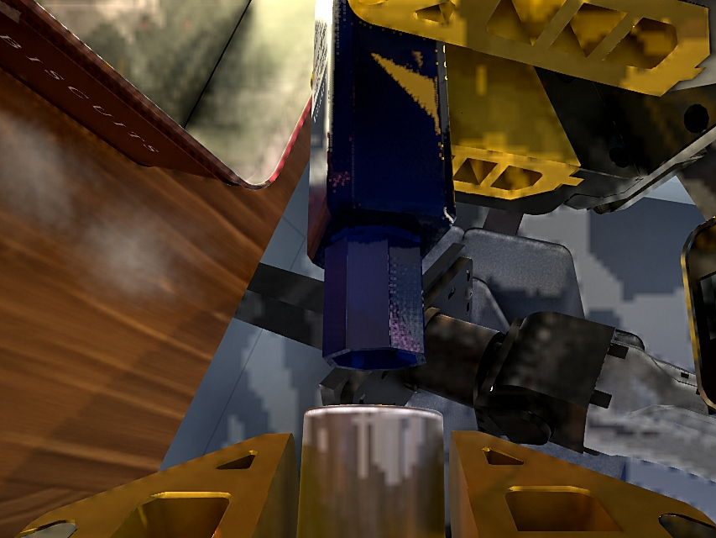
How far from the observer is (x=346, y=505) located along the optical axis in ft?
0.252

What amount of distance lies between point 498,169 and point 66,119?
15.2 cm

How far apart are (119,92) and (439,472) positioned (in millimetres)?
136

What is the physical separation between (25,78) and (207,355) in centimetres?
14.9

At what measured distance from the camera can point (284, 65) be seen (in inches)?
9.15

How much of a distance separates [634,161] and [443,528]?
0.105 metres

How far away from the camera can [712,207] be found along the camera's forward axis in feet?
0.492

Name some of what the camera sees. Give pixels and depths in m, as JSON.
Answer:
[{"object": "navy blue lotion bottle", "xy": [390, 211], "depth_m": 0.087}]

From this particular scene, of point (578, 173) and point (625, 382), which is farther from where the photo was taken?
point (625, 382)

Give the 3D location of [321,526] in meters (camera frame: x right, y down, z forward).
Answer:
(-0.005, 0.034, 0.078)

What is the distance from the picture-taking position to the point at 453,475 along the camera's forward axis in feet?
0.286

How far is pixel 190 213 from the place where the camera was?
0.259m

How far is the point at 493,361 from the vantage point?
1.413ft

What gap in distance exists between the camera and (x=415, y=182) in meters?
0.089

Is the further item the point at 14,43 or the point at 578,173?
the point at 14,43

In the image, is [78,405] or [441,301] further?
[441,301]

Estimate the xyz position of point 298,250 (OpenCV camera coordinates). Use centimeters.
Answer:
(-16.1, -4.9, 157.9)

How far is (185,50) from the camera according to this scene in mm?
235
